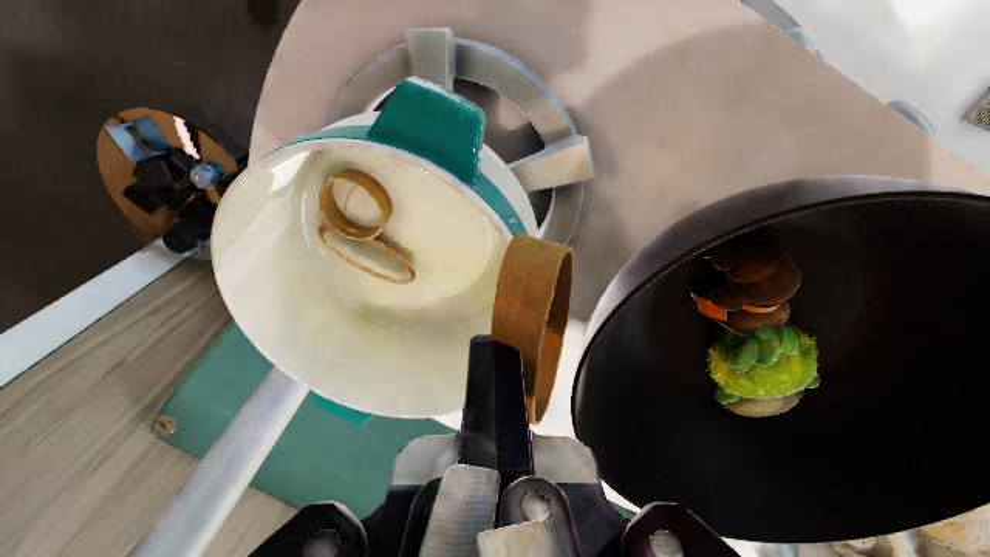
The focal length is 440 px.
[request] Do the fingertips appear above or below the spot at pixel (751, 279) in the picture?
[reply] The fingertips appear below the spot at pixel (751, 279) in the picture.
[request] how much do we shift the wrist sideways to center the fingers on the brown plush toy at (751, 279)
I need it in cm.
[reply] The left/right displacement of the brown plush toy at (751, 279) relative to the tool tip is 10.1 cm right.
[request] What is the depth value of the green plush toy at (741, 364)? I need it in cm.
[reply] The green plush toy at (741, 364) appears at a camera distance of 19.2 cm.
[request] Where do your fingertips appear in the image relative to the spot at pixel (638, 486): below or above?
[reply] In the image, the fingertips are above the spot at pixel (638, 486).
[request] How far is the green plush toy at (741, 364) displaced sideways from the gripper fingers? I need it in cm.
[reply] In the left-right direction, the green plush toy at (741, 364) is displaced from the claw by 10.7 cm right.
